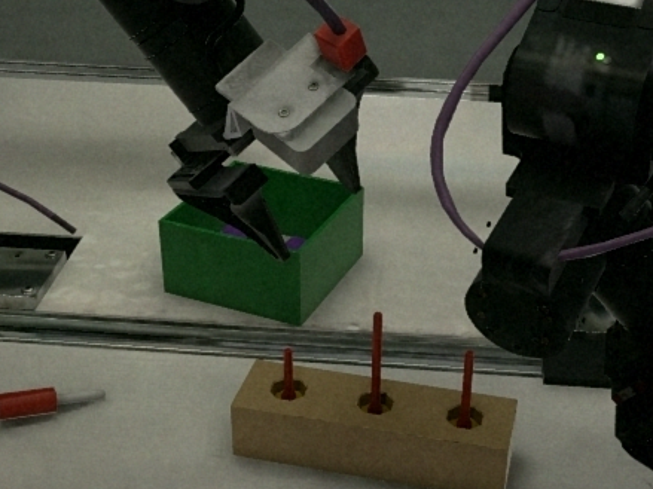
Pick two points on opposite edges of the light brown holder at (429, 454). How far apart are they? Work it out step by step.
True span: about 19.1 cm
Edges: (230, 407), (511, 450)
Span in the image = sqrt((511 - 230)^2 + (450 - 407)^2) = 284 px
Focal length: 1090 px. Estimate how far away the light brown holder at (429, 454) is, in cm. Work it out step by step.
Depth = focal length * true span / span in the image = 1090 * 19.1 / 284 = 73.3 cm
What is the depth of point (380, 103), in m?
1.323
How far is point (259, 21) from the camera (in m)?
1.689
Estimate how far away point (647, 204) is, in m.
0.599
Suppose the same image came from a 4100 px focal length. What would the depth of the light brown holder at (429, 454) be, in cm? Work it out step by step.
Depth = focal length * true span / span in the image = 4100 * 19.1 / 284 = 275.7 cm
